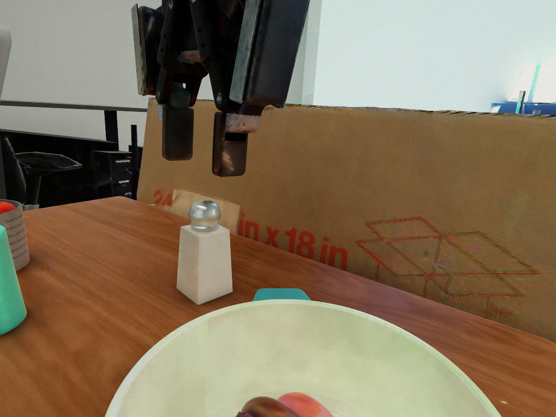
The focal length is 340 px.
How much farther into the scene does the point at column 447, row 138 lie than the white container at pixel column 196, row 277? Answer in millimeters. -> 55
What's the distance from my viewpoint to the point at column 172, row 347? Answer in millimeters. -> 137
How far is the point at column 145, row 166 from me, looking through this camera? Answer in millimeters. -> 568
